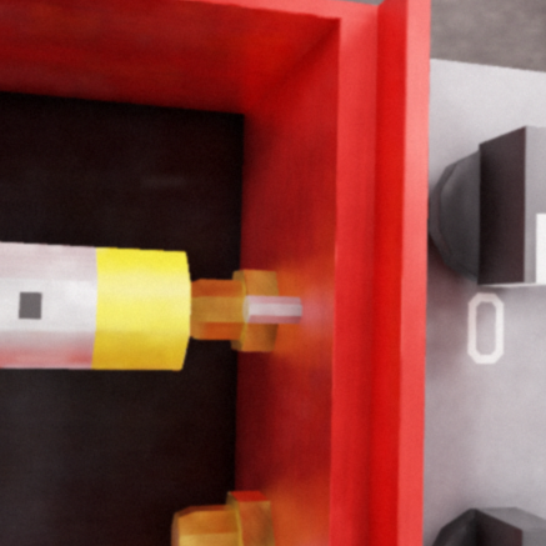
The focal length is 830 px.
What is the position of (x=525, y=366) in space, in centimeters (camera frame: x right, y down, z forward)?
(6.2, 2.3, 20.4)

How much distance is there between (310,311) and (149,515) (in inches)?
3.56

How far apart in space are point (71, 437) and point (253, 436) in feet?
0.164

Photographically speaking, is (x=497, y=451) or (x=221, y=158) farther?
(x=221, y=158)

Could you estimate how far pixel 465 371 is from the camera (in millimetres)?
199

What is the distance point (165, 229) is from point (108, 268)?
0.248 feet

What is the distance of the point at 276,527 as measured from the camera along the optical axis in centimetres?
19.5

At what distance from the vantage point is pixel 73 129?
0.755ft

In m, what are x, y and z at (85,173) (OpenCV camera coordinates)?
(-0.052, -0.028, 0.230)

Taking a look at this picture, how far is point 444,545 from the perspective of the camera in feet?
0.622

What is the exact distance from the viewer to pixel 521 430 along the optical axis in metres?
0.202

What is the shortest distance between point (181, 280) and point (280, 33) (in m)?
0.057

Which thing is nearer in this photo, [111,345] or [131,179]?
[111,345]

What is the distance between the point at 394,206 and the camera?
0.512 ft

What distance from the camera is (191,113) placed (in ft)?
0.785

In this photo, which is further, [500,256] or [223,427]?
[223,427]

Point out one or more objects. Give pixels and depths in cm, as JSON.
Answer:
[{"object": "white bar", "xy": [46, 295], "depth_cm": 15.5}]

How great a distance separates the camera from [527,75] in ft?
0.682
